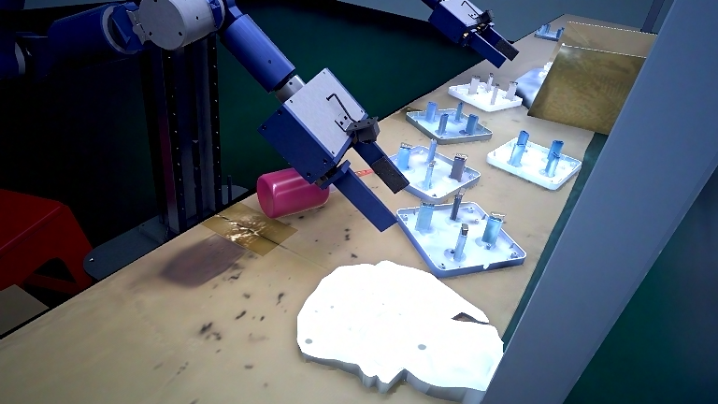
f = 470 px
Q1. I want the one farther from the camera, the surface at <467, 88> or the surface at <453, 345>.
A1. surface at <467, 88>

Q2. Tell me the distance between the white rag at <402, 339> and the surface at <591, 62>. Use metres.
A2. 0.867

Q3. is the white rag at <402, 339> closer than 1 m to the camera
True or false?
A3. true

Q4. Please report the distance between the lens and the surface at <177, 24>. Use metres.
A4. 0.453

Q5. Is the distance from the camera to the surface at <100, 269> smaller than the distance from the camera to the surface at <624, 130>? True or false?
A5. false

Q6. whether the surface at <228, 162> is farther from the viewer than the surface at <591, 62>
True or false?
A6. true

